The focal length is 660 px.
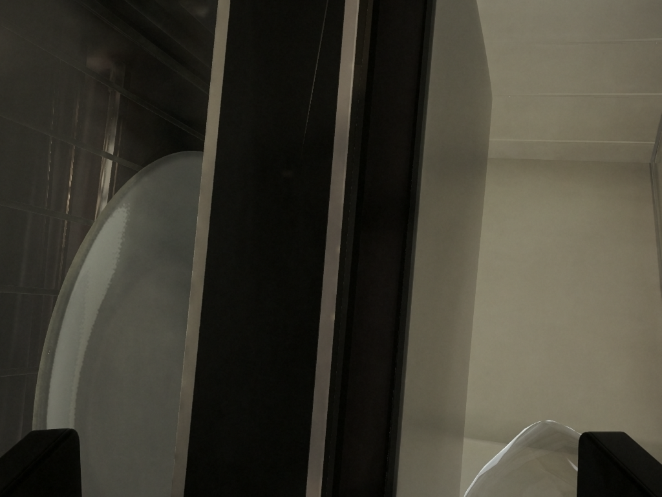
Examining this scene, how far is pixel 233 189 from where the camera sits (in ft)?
0.309

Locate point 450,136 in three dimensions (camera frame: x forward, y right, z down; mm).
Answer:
(200, 37, -34)

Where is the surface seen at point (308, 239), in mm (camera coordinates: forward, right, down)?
(91, -3, -1)

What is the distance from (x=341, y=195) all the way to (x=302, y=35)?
24 millimetres

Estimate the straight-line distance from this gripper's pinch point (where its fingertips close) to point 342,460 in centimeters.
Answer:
2.6

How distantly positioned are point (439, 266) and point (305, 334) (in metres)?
0.109

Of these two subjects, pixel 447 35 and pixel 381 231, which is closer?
pixel 381 231

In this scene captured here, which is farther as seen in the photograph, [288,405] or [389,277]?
[389,277]

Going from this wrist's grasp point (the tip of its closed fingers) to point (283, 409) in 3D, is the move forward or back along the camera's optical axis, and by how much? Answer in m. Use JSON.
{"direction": "back", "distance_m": 0.036}

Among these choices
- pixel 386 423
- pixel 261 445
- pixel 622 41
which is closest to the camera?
pixel 261 445

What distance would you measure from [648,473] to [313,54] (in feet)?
0.249

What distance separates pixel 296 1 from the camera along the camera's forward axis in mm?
94

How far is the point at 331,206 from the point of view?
92 mm

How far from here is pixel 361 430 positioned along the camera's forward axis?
0.490 ft

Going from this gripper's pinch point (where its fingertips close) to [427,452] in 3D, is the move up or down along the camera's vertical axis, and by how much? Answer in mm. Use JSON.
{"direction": "down", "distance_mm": 20}

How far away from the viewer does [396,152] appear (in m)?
0.155

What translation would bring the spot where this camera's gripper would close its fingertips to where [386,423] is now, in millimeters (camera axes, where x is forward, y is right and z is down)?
(23, 13, 1)

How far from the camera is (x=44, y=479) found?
9.8 cm

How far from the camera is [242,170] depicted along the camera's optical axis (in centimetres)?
9.4

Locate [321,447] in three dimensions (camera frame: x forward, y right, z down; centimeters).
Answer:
(8.9, -0.1, 2.7)

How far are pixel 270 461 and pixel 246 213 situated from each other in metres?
0.034

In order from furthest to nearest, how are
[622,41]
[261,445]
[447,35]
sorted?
[622,41], [447,35], [261,445]

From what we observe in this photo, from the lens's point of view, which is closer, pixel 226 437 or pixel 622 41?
pixel 226 437

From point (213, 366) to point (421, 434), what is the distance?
0.102 meters

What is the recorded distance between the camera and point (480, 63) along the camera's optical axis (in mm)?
264

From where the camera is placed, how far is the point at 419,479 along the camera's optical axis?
180 mm
